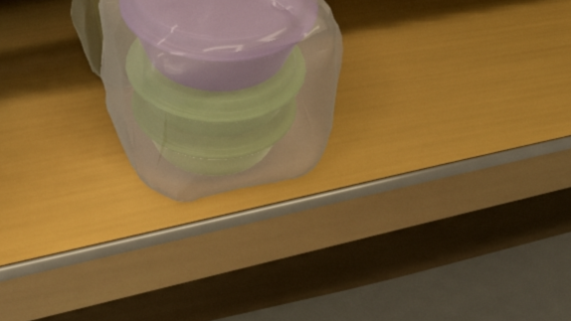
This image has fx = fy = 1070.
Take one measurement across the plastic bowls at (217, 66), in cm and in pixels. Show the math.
Physical size ≈ 24.4 cm
Endpoints: (104, 84), (342, 47)
Size in pixels = √((342 − 104)² + (84 − 47)²) = 241 px
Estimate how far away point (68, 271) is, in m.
0.99
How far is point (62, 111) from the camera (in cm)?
114.9
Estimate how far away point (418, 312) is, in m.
1.21
